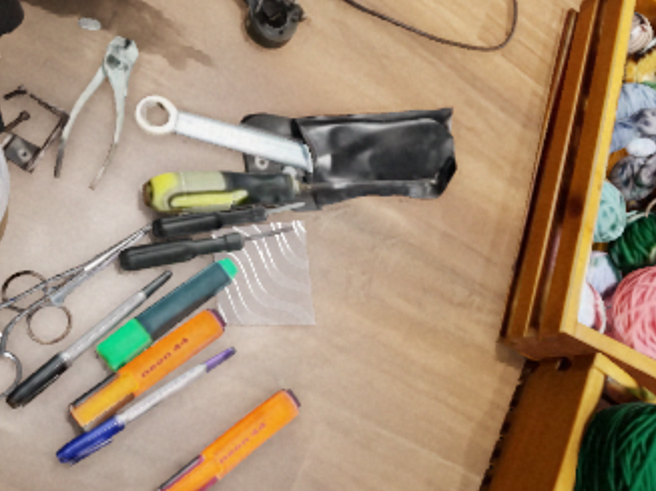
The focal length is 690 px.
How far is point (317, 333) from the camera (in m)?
0.578
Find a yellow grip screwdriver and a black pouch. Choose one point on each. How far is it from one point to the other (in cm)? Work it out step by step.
Yellow grip screwdriver: at (161, 195), depth ≈ 51.3 cm
Black pouch: at (332, 159), depth ≈ 60.3 cm
Gap across the image ≈ 12.5 cm
Depth gap = 60.3 - 51.3 = 9.0 cm
Distance = √(gap across the image² + depth gap²) = √(12.5² + 9.0²) = 15.4 cm
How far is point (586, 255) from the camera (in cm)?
61.5
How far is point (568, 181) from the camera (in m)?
0.683
